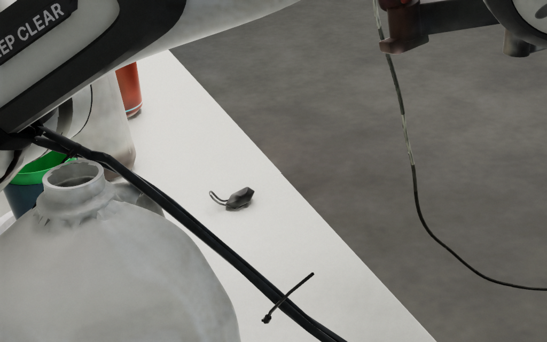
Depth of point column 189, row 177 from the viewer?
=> roughly 39.4 inches
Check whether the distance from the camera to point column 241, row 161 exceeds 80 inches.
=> no
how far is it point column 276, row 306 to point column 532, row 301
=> roughly 68.7 inches
